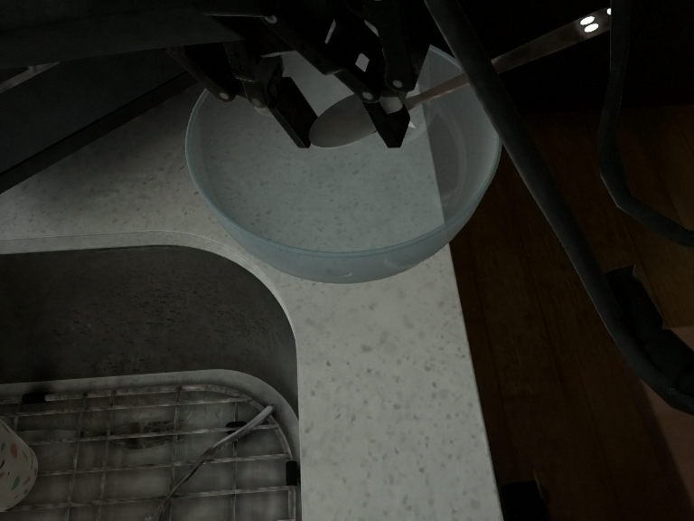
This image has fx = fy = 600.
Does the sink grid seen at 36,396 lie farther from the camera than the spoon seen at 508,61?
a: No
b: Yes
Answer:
b
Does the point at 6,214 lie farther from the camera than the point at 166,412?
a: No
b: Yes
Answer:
a
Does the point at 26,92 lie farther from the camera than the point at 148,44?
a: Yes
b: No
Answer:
a
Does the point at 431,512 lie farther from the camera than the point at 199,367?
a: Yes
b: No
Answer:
b
